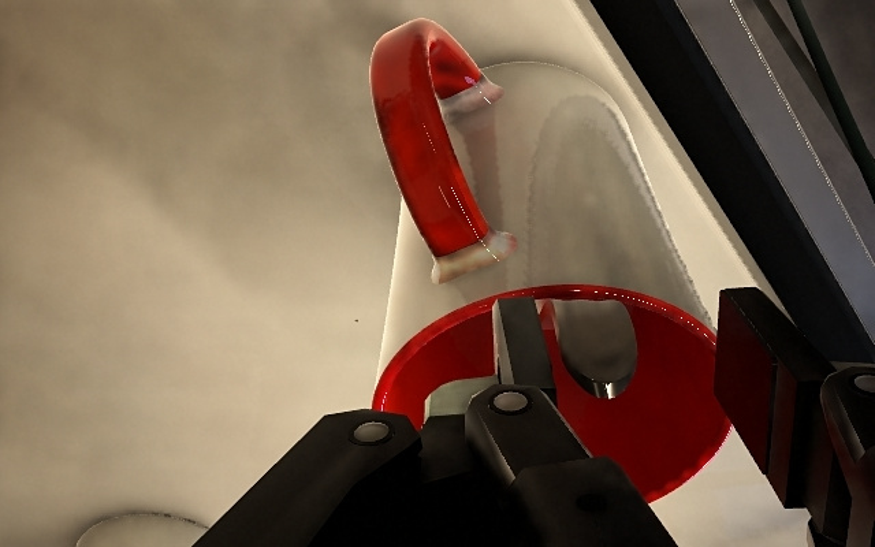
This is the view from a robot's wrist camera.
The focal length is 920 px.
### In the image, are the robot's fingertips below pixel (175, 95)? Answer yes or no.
Yes

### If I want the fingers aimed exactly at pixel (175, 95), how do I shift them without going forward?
Left 11.4 centimetres / up 2.3 centimetres

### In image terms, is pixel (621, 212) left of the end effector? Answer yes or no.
No

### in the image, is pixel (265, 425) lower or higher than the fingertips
Lower

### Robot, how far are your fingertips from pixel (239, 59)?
16.8 centimetres

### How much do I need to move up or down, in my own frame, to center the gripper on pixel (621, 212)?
Up 0.6 centimetres

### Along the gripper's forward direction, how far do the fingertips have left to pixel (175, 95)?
14.1 centimetres

